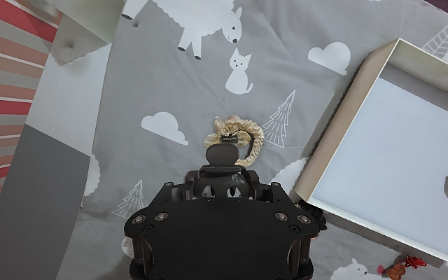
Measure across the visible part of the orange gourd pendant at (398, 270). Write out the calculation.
True span ~ 3.3 cm
Endpoints: (389, 277), (405, 267)
Span in pixels = sqrt((405 - 389)**2 + (277 - 267)**2) = 19 px
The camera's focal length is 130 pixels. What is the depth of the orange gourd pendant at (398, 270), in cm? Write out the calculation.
Distance from the camera = focal length * true span / span in pixels = 130 * 3.3 / 19 = 22.6 cm
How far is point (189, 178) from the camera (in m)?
0.118
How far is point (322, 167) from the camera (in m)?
0.193
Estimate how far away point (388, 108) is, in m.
0.208
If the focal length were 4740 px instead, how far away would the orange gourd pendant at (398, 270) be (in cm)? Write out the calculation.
Distance from the camera = focal length * true span / span in pixels = 4740 * 3.3 / 19 = 823.3 cm
